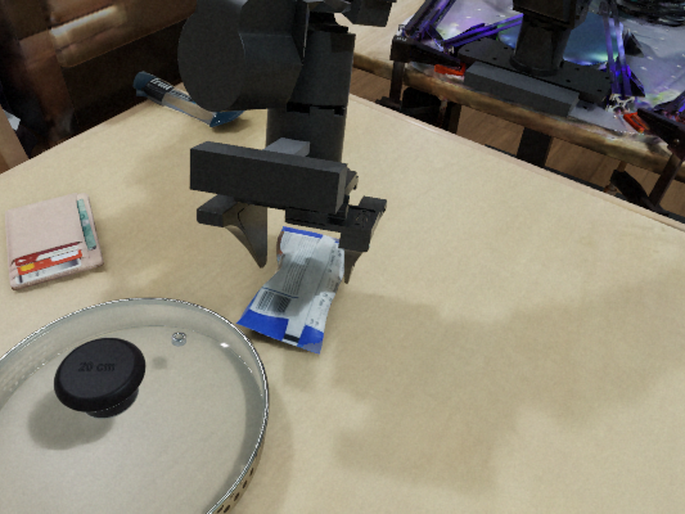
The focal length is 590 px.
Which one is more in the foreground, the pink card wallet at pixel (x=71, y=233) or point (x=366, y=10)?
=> point (x=366, y=10)
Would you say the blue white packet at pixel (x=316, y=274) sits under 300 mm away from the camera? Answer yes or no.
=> no
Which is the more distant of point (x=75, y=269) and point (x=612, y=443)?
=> point (x=75, y=269)
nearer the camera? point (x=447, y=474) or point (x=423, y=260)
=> point (x=447, y=474)
